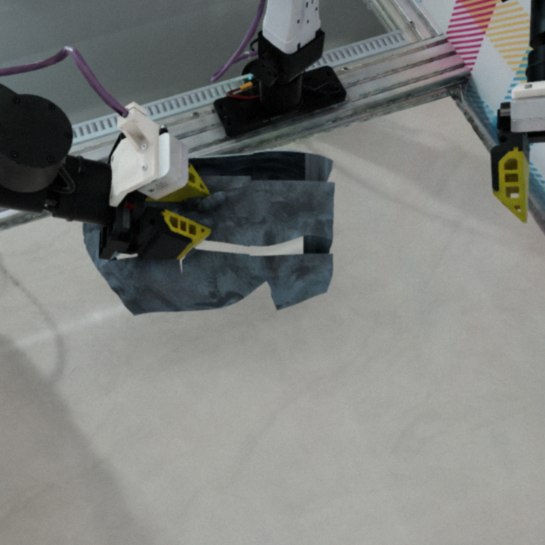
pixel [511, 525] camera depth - 680 millimeters
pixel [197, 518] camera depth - 687 millimeters
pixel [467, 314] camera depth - 800 millimeters
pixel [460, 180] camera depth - 900 millimeters
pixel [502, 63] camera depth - 919 millimeters
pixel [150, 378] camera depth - 764 millimeters
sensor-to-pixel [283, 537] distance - 677 millimeters
